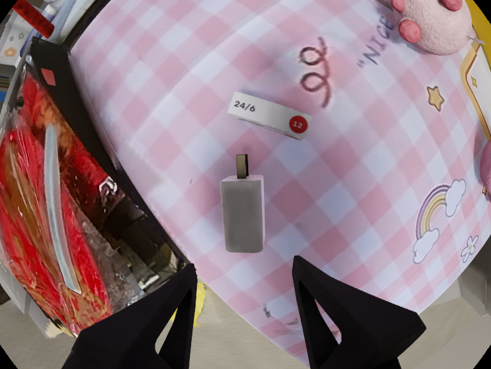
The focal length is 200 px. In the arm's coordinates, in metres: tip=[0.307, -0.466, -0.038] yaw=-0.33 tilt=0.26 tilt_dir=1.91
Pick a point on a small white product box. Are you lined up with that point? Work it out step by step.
Small white product box: at (282, 122)
Where the gripper would land: (248, 252)
Error right in the picture ≈ 0.024 m
Error up in the picture ≈ 0.082 m
Picture right, in the arm's axes = (cos(yaw), sin(yaw)) = (cos(-0.33), sin(-0.33)) = (0.946, -0.324)
Picture up, in the arm's axes = (-sin(yaw), cos(yaw)) = (0.324, 0.946)
Move = error right × picture right + error up × picture up = 0.024 × (0.946, -0.324) + 0.082 × (0.324, 0.946) = (0.049, 0.070) m
New position = tip + move = (0.307, -0.466) + (0.049, 0.070) = (0.356, -0.396) m
Distance to move = √(0.049² + 0.070²) = 0.085 m
Lined up (within 0.02 m)? 0.085 ≥ 0.02, so no
